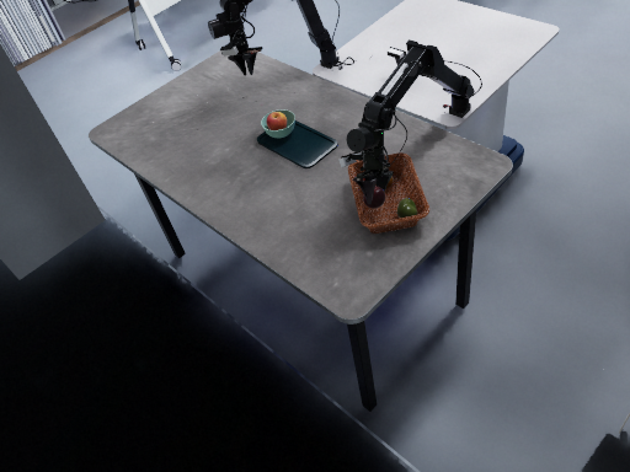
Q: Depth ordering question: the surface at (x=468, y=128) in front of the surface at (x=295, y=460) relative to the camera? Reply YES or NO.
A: NO.
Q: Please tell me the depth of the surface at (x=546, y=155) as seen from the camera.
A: 9.5 ft.
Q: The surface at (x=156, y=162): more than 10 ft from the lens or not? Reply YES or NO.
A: NO.
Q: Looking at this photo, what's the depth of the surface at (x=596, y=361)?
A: 7.0 ft.
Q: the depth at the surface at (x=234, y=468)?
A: 6.8 ft.
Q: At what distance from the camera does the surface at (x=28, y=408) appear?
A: 7.8 ft.
